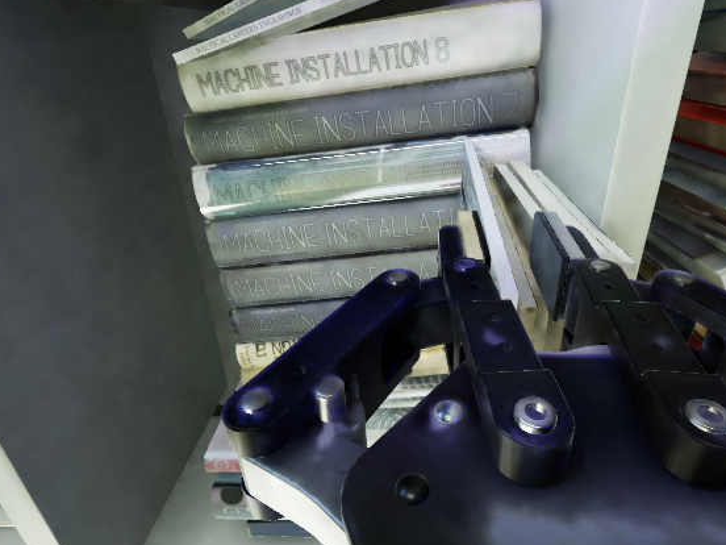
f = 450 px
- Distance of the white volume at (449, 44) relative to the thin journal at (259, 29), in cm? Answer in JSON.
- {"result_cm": 12.1}
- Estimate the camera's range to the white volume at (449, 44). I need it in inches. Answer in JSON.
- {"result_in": 11.6}
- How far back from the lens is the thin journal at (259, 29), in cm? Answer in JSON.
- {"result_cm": 27.1}
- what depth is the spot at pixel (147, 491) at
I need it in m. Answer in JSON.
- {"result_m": 0.495}
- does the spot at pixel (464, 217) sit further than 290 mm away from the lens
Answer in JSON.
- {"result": false}
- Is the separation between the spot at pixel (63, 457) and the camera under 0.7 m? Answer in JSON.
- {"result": true}
